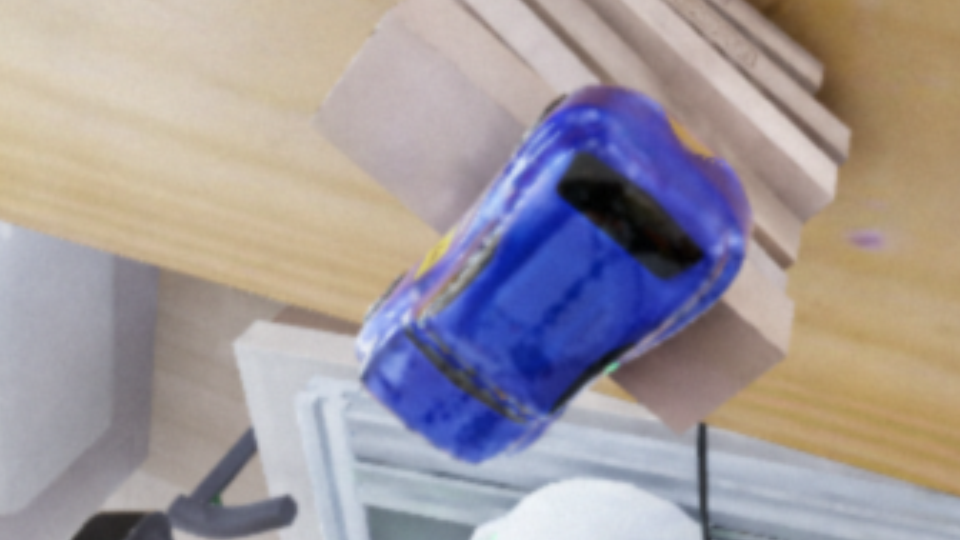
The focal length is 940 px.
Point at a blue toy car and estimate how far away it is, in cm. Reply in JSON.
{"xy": [607, 252], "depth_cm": 11.2}
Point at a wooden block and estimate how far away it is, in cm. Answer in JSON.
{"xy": [812, 112], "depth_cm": 18.9}
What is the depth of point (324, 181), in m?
0.255
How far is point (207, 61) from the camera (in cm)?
24.6
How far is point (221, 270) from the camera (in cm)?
27.9
